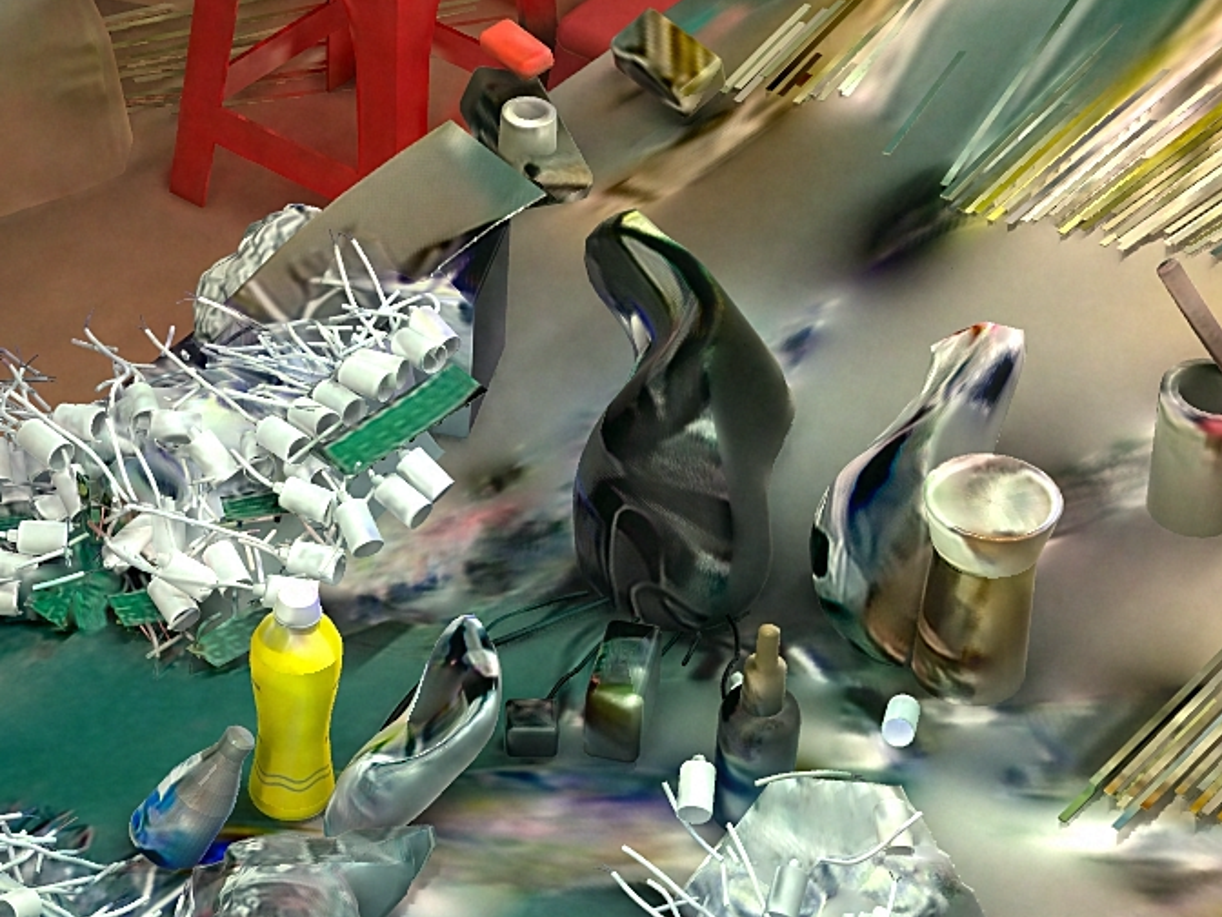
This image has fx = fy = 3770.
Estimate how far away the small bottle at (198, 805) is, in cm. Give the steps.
True span ≈ 5.5 cm
Edges: (161, 782), (224, 822)
Span in pixels = sqrt((224 - 161)^2 + (822 - 782)^2) = 75 px
Depth = focal length * true span / span in pixels = 3770 * 5.5 / 75 = 276.5 cm
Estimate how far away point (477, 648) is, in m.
2.841
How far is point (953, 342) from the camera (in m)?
3.214
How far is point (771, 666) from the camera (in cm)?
284.1
